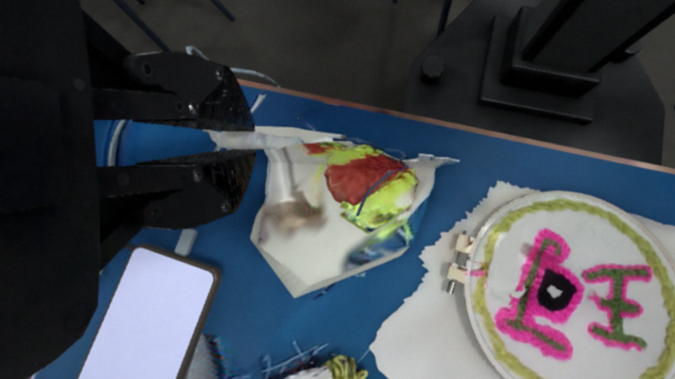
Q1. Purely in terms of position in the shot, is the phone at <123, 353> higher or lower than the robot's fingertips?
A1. lower

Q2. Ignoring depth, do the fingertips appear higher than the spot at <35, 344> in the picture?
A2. yes

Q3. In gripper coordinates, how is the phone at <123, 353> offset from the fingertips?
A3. left 0.108 meters, down 0.155 meters, forward 0.024 meters

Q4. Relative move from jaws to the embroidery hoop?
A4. right 0.208 meters, down 0.116 meters, forward 0.051 meters

